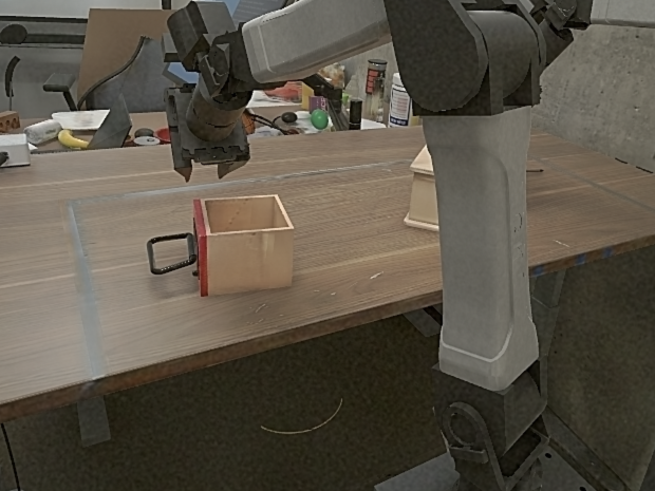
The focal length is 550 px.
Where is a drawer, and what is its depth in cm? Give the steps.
Position in the image: (237, 253)
Edge pixels: (146, 250), (293, 242)
Size in the image = √((293 − 146)² + (250 − 242)²) = 147 px
Actual size ≈ 19.8 cm
Depth = focal length × actual size ÷ size in the image = 550 × 19.8 ÷ 147 = 74.1 cm
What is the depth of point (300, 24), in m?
0.45
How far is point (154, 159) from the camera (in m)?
1.15
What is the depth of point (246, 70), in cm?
50.2
